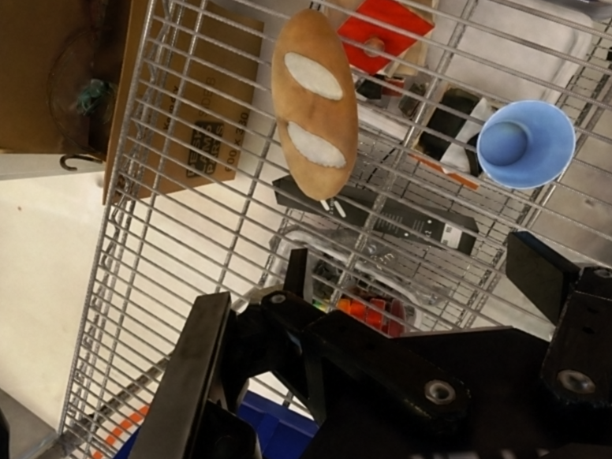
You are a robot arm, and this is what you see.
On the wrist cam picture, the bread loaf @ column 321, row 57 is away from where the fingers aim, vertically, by 0.09 meters up.
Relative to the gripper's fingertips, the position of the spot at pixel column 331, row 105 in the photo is higher.
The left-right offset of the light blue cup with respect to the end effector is 0.10 meters to the right.
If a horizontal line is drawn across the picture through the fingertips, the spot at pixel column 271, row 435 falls below it.
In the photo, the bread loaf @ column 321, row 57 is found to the left of the gripper.
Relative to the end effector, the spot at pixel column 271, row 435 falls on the left.
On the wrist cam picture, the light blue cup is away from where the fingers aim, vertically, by 0.03 meters up.
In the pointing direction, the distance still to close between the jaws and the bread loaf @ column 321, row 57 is 0.12 meters.
